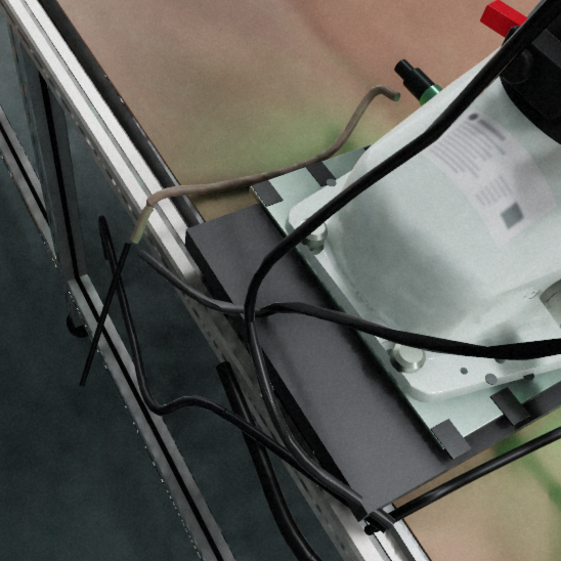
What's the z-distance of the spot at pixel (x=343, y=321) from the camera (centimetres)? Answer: Depth: 29 cm.
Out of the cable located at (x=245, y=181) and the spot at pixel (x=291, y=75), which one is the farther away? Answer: The spot at pixel (x=291, y=75), it's more distant.
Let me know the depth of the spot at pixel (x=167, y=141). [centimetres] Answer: Around 44 cm.
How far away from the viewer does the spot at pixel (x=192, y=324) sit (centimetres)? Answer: That's 124 cm.
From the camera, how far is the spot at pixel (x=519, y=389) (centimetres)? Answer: Estimated at 34 cm.
